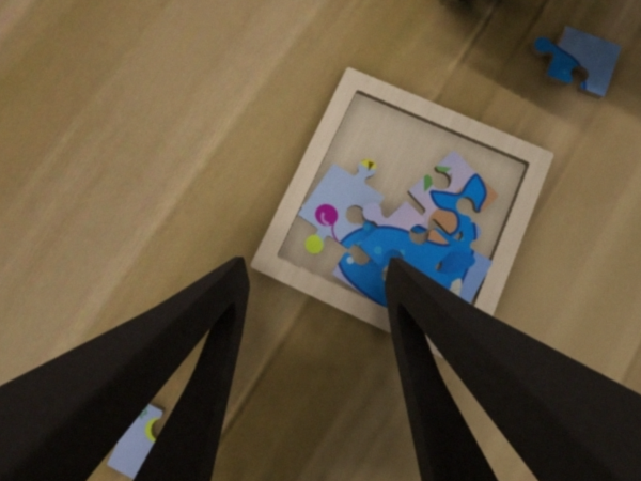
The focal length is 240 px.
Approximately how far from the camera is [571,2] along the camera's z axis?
133 mm

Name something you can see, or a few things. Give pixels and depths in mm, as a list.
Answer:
- wooden puzzle board (339, 139): 121 mm

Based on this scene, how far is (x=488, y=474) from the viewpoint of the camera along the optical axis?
5.4cm

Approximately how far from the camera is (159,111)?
126mm

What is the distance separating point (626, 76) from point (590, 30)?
0.03 meters

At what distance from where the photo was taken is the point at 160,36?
0.13 meters

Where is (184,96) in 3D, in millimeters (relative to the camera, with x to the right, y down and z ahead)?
(-71, -75, 127)

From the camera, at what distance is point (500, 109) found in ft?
0.41

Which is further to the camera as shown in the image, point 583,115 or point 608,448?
point 583,115

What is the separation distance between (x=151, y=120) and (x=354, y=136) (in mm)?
104

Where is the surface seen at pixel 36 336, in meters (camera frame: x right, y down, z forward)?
(-0.133, 0.045, 0.114)

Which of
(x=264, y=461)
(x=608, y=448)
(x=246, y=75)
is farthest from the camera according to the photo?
(x=246, y=75)

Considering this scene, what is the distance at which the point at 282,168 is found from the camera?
0.12 meters

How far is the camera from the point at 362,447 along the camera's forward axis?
0.11m

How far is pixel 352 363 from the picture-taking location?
0.369 feet

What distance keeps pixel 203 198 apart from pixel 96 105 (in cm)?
7.6

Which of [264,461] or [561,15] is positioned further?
[561,15]

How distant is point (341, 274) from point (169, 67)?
0.14 m
